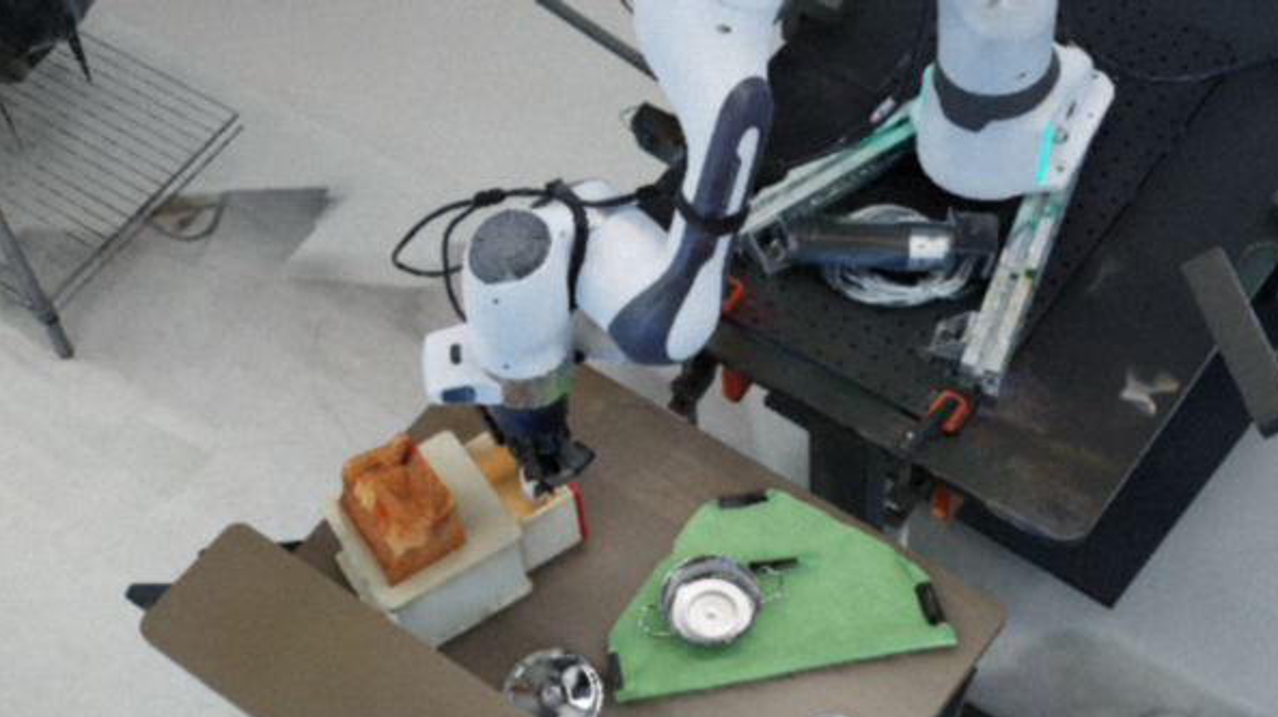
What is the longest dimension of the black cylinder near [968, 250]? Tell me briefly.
Estimated 0.7 feet.
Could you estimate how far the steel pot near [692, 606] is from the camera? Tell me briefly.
The depth is 6.8 feet.
